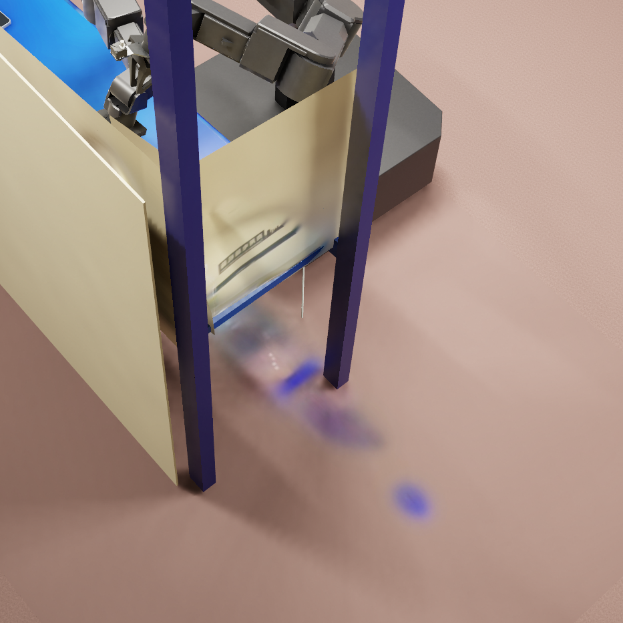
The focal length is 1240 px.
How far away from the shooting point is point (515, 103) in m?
3.778

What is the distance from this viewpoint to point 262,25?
2446 millimetres

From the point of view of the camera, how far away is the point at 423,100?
3449 millimetres

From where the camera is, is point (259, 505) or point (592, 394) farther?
point (592, 394)

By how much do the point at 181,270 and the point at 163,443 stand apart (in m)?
0.798

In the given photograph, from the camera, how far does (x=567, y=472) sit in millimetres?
3146

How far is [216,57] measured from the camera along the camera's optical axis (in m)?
3.498

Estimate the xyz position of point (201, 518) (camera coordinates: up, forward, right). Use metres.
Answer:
(-0.506, 3.038, -0.269)

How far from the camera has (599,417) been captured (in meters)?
3.232

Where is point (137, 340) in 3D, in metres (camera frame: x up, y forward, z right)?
(-0.061, 2.595, -0.364)

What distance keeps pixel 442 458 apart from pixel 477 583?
0.334m

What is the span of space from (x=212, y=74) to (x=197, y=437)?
1.147 metres

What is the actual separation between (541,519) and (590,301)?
0.670 meters

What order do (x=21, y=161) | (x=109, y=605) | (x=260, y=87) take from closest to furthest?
(x=21, y=161), (x=109, y=605), (x=260, y=87)

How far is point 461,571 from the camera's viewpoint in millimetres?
2997

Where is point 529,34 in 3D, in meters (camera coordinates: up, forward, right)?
(0.878, 3.931, 0.690)

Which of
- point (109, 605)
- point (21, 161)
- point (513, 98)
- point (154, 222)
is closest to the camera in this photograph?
point (154, 222)

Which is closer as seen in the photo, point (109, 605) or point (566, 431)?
point (109, 605)

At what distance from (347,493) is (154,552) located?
494 mm

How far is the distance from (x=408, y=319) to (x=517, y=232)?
44.2 centimetres

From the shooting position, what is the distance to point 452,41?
3901 mm

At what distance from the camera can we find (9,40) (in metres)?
2.322

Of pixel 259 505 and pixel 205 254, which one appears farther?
pixel 259 505
